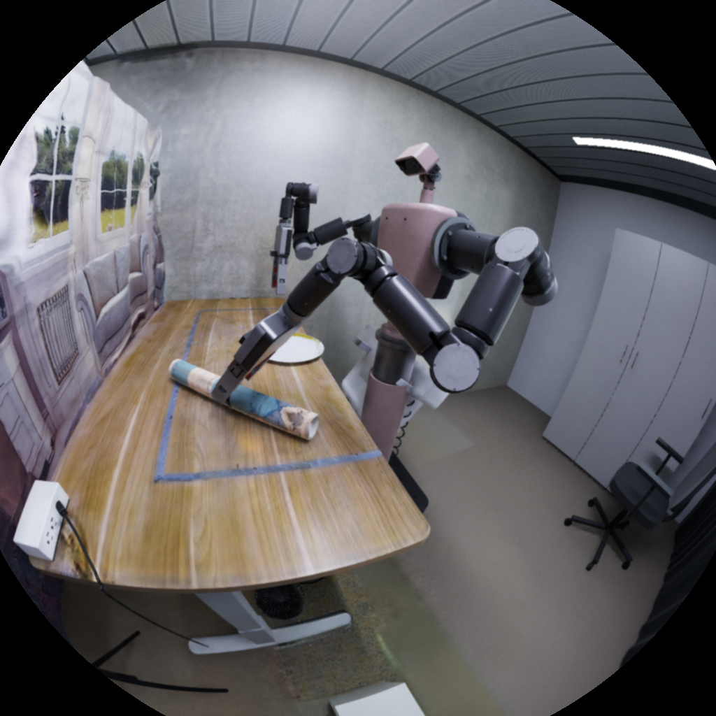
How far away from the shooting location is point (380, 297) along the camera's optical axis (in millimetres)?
412

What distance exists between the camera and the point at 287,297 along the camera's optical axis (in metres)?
1.611

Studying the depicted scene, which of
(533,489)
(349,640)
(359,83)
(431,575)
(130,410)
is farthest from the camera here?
(533,489)

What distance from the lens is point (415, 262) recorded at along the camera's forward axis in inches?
27.26

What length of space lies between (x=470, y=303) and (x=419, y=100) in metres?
1.809

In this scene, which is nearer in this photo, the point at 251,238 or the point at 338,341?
the point at 251,238

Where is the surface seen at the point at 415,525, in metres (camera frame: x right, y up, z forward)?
(0.100, -0.291, 0.421)

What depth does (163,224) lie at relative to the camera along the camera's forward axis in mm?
1131

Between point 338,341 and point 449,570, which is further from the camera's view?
point 338,341

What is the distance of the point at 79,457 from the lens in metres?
0.353

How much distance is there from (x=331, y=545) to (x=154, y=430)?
1.494 feet

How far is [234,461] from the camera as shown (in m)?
0.489

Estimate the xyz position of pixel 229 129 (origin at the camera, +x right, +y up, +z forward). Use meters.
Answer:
(-0.680, 1.210, 1.025)

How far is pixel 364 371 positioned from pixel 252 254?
916mm

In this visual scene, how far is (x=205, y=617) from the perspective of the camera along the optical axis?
0.650 meters

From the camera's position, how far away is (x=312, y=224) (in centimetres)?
146.5

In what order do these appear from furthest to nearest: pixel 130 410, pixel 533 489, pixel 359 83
pixel 533 489
pixel 359 83
pixel 130 410

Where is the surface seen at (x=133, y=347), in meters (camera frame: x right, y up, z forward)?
(-0.824, 0.037, 0.796)

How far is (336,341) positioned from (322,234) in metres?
0.910

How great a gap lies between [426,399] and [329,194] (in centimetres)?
124.7

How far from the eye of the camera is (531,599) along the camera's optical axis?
2.696 ft

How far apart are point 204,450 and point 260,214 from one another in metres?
1.303

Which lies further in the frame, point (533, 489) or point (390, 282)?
point (533, 489)
